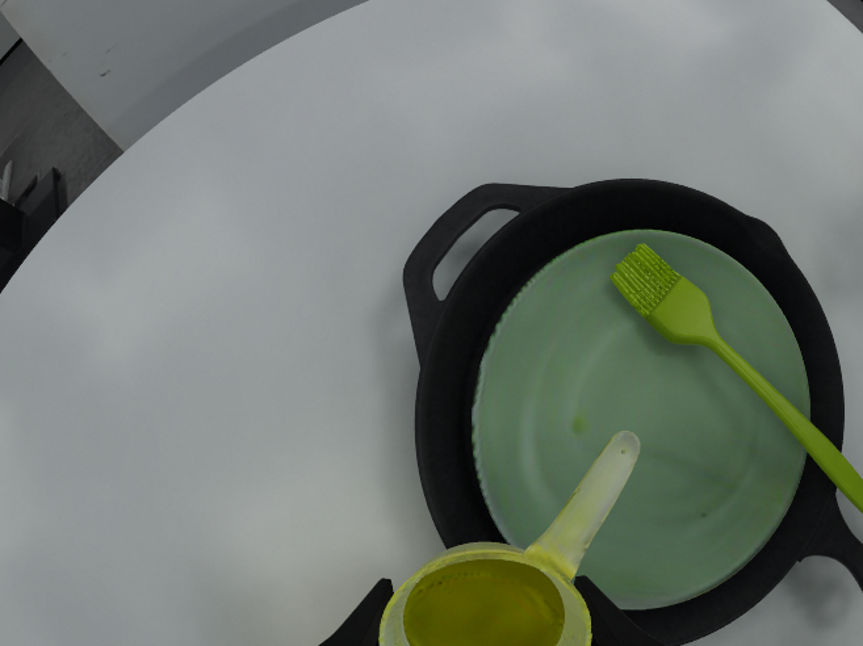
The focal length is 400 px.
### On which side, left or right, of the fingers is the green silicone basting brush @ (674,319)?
Right

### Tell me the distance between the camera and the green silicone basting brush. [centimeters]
17.0 cm

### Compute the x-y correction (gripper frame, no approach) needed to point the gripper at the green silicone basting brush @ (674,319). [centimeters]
Right by 9.0 cm and up by 6.6 cm

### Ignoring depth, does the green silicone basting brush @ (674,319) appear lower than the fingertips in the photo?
No

